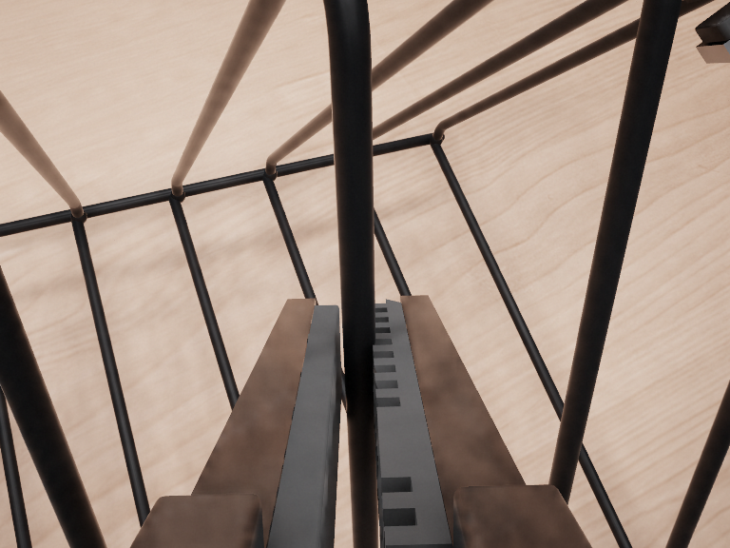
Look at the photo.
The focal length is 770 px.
which one is more distant point column 202, row 334 or the black wire rack at column 355, row 119
=> point column 202, row 334
Please compare point column 421, row 405 and point column 663, row 209 and say which is nearer to the camera.
=> point column 421, row 405
which one is more distant point column 500, row 401 or point column 116, row 407
=> point column 500, row 401
What is the depth value of point column 172, row 339 in m? Digits only.
=> 0.26
Along the viewing direction, how far away is point column 55, row 230 in m? Digits only.
=> 0.27
What's the 3D distance point column 172, row 339 to the black wire rack at column 355, row 119 in m? Digits only.
=> 0.20
